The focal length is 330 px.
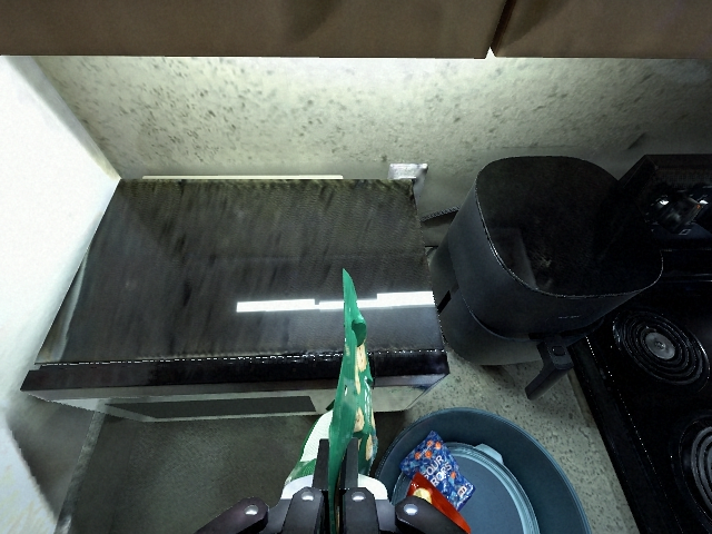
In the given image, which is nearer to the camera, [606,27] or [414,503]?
[414,503]

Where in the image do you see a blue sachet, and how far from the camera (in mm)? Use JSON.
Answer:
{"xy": [446, 470], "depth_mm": 517}

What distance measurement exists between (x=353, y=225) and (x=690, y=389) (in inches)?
27.50

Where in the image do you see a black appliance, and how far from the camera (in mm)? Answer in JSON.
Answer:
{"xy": [514, 256], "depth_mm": 457}

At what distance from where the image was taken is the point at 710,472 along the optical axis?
525 millimetres

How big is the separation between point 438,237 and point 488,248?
31.7cm

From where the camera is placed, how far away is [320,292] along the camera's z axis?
0.428m

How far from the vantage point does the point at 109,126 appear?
0.488m

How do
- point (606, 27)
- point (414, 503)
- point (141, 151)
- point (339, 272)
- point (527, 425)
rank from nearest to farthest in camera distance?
point (414, 503)
point (606, 27)
point (339, 272)
point (141, 151)
point (527, 425)

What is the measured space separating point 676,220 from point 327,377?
1.985 ft

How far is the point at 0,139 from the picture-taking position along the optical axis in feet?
1.195

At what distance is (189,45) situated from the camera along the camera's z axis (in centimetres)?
14.4

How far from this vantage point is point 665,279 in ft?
2.360

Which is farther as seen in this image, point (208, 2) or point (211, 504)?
point (211, 504)

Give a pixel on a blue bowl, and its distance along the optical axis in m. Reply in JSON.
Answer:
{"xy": [463, 422], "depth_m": 0.532}

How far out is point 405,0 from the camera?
13.5 centimetres

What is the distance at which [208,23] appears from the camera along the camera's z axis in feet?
0.452

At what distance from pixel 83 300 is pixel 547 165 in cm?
71.0

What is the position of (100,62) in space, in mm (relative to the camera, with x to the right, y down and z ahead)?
(-325, -260, 414)

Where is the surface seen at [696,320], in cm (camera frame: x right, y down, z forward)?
(71.9, 11.4, 68.5)
